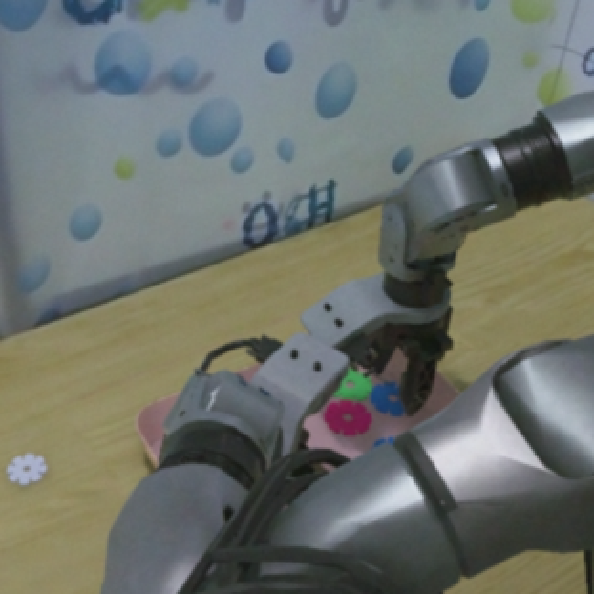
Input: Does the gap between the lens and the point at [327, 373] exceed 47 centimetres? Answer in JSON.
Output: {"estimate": true}
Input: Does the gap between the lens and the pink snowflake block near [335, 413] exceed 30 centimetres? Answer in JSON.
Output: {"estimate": true}
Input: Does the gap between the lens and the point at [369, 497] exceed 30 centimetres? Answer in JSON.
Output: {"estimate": true}
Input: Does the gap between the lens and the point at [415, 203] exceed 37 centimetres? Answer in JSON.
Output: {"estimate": true}
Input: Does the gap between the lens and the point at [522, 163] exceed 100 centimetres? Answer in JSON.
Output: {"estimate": false}
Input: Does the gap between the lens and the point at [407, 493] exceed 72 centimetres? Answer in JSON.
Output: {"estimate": false}
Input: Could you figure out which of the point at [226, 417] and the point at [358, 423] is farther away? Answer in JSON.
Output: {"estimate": "point at [358, 423]"}
